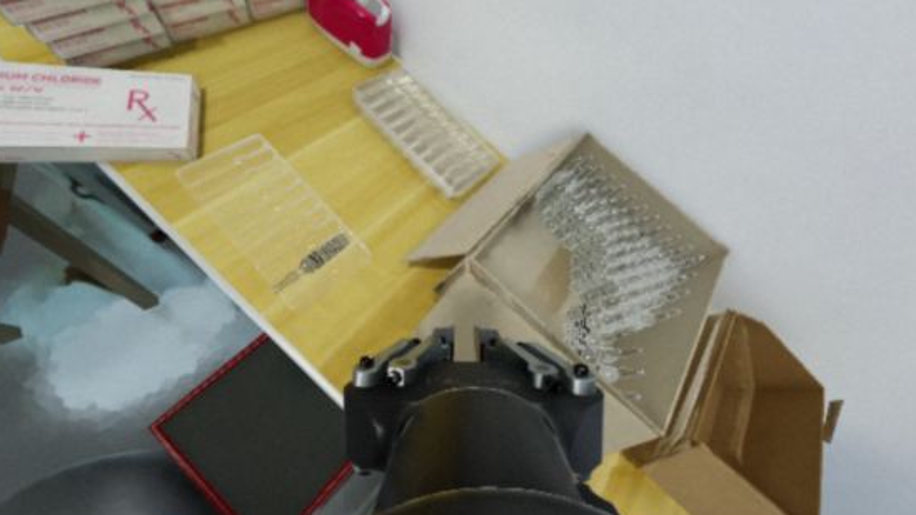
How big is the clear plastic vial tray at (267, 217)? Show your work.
Physical size ≈ 21.0 cm
Opposite edges: (217, 151), (336, 286)
Size in the image = √((336 − 217)² + (286 − 151)²) = 180 px
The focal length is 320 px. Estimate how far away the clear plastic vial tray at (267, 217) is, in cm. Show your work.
Depth = focal length × physical size / size in the image = 320 × 21.0 / 180 = 37.3 cm
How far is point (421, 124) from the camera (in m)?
0.445
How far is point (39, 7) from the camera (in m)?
0.297
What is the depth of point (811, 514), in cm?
28.5
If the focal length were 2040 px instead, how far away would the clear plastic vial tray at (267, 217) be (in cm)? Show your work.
Depth = focal length × physical size / size in the image = 2040 × 21.0 / 180 = 238.0 cm
